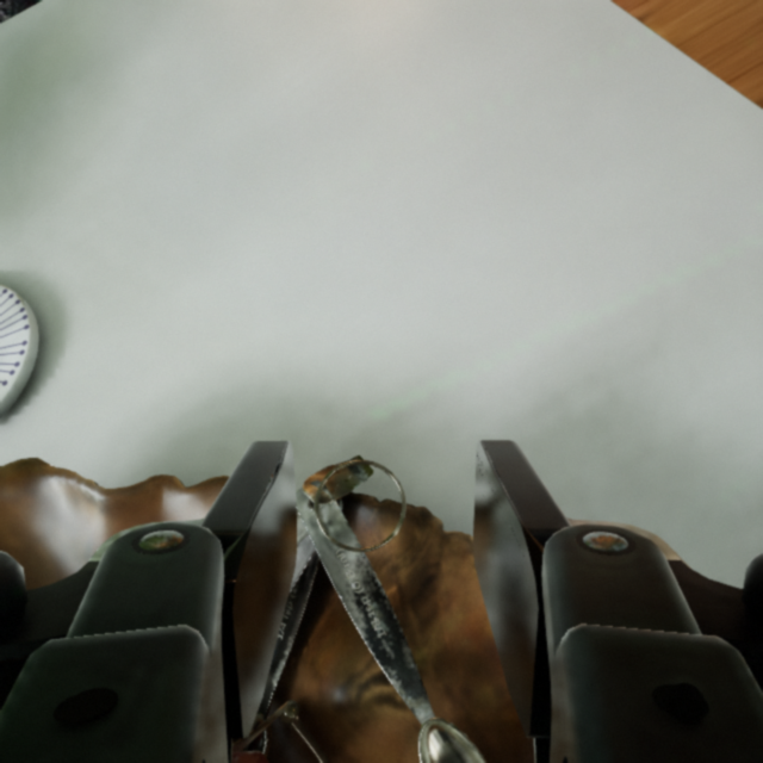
<question>How much should the claw move across and up or down to aim at the measuring spoons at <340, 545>?</question>
<answer>1.4 centimeters to the left, 5.9 centimeters down.</answer>
<question>how far ahead of the gripper tips is the measuring spoons along its axis</question>
<answer>10.0 centimeters.</answer>
<question>To grab the spot at <273, 144>, do I steer left or right?</question>
<answer>Left.</answer>
